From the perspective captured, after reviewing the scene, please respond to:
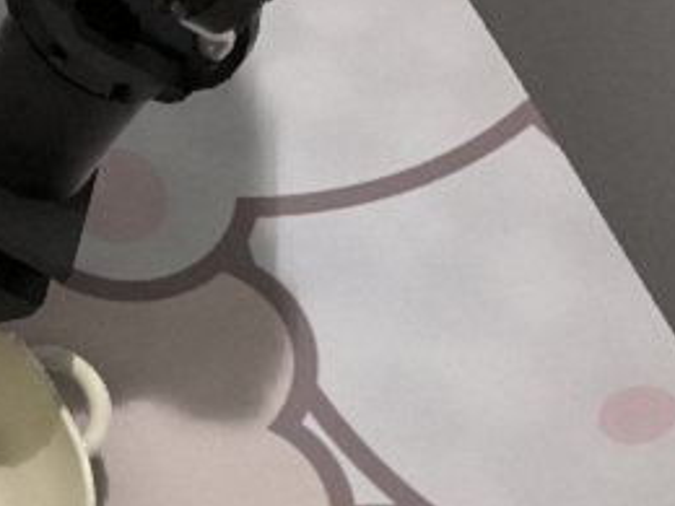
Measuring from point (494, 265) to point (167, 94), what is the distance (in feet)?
0.767

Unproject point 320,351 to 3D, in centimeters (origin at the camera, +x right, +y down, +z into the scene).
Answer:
(-0.7, 4.0, 93.6)

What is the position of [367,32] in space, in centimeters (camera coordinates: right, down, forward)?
(1.3, -9.7, 102.1)

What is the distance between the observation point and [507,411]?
36.82 inches

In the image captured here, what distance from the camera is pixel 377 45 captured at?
1.018 metres

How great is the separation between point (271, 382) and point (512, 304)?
0.357ft

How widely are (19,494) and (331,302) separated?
0.515 feet

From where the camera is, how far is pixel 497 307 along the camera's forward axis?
3.147 feet

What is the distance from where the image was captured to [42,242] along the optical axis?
0.791m

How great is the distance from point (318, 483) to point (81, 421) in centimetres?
9.6

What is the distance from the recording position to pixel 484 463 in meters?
0.922

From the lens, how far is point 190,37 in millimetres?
801

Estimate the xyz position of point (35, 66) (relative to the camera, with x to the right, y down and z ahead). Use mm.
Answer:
(-101, -62, 767)

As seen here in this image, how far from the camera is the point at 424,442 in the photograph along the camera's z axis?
922mm

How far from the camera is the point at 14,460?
87.7 centimetres

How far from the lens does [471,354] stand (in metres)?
0.946
